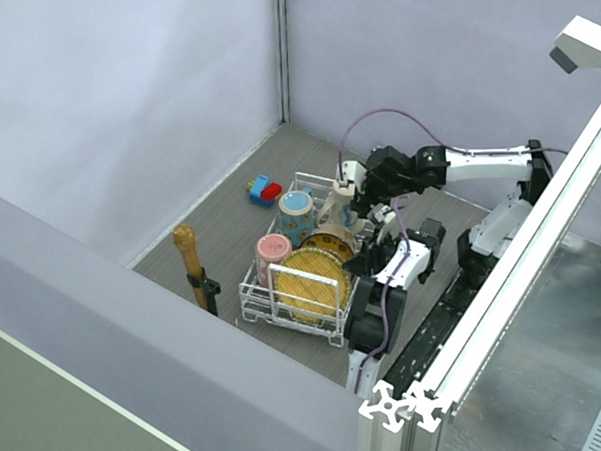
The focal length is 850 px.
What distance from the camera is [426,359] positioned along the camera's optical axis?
198.0 centimetres

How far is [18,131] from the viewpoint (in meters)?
1.71

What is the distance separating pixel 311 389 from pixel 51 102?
1.08m

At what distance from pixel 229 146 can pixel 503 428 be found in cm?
109.3

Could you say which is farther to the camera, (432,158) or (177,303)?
(432,158)

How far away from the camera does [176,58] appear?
6.724 feet

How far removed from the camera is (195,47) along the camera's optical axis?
6.888ft

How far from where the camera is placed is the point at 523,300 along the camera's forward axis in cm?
89.1

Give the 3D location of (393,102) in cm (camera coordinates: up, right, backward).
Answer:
(33.6, 25.4, -233.0)

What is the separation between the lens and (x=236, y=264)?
2.19 metres

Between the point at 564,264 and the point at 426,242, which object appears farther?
the point at 564,264

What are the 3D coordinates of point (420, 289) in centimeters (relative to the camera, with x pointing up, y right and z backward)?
(-16.0, 30.1, -212.5)

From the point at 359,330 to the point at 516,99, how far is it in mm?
843

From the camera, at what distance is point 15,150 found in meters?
1.72

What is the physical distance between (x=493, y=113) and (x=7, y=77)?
117.0 cm

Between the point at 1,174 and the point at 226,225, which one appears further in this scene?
the point at 226,225

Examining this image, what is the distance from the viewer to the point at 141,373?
1.16 m
